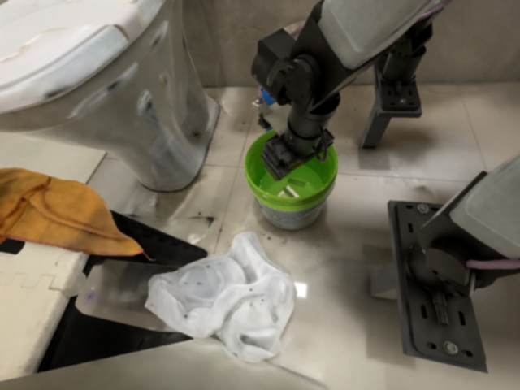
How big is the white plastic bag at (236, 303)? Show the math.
Actual span ≈ 20.4 cm
Edge pixels: (179, 332), (291, 277)
Span in pixels = √((291 − 179)² + (332 − 277)²) = 125 px
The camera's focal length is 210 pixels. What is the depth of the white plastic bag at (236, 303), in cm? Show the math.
Distance from the camera = focal length × actual span / span in pixels = 210 × 20.4 / 125 = 34.3 cm
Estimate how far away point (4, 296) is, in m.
0.240
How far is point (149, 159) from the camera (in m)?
0.557
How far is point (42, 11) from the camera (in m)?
0.371
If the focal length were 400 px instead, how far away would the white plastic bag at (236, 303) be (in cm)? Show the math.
Distance from the camera = focal length × actual span / span in pixels = 400 × 20.4 / 125 = 65.3 cm
